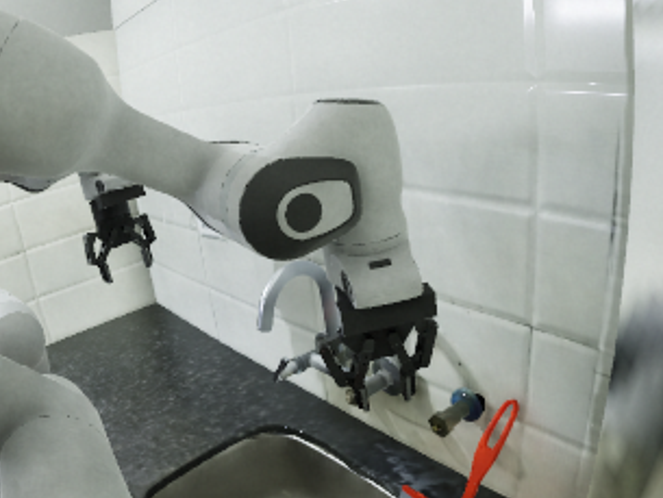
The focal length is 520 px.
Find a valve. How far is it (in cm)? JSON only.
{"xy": [451, 416], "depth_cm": 72.8}
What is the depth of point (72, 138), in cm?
29.5
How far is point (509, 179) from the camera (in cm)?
59.8
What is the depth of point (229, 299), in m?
1.220
